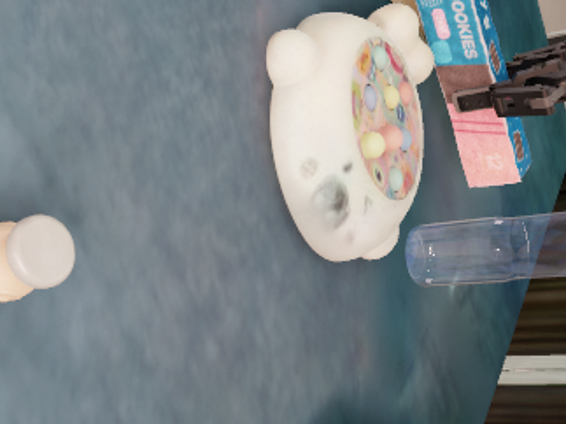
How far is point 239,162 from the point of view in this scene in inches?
29.63

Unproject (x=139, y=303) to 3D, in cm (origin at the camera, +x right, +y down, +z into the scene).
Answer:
(-9.0, 5.8, 63.3)

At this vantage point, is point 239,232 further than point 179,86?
Yes

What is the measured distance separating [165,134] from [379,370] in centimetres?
35.9

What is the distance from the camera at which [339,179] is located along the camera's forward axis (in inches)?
31.54

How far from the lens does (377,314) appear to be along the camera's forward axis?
93.4cm

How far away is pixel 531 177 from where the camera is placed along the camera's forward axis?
141.0 cm

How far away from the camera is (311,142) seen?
2.586ft

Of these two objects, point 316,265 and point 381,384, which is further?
point 381,384

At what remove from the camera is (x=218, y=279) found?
0.712 m

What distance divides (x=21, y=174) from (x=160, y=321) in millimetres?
147

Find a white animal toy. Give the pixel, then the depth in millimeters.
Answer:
[321,127], 792 millimeters

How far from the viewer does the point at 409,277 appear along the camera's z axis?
1.006m

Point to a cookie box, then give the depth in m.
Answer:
(500,144), 0.996 m

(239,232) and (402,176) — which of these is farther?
(402,176)

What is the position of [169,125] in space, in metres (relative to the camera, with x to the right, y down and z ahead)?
(-0.077, -0.059, 0.680)

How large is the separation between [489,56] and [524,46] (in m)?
0.512

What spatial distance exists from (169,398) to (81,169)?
0.161 m

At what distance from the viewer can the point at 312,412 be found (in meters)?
0.810

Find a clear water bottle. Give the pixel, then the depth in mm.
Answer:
(537, 246), 931 mm
